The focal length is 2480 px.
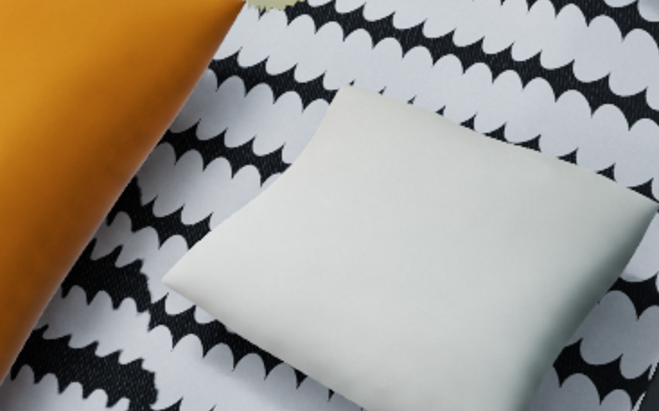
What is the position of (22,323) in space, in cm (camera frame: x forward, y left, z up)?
(148.3, 18.3, -7.1)

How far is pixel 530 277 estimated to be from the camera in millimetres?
1440

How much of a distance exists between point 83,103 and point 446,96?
0.812 feet

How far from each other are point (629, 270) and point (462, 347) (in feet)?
0.601

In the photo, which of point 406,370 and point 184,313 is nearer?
point 406,370

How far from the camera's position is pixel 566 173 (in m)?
1.488

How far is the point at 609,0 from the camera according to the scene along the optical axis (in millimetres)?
1672

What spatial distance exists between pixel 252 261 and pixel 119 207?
0.156 metres

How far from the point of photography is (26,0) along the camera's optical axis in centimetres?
158.2

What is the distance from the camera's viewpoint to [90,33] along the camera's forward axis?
1.560 m

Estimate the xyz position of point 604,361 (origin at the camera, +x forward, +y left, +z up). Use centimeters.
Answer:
(151.1, -16.8, -9.5)

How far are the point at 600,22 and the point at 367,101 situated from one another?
204mm

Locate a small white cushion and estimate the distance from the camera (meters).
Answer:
(448,221), 1.460 meters

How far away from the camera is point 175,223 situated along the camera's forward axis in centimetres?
157.8

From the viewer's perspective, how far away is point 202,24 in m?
1.596

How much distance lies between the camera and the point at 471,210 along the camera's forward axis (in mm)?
1464
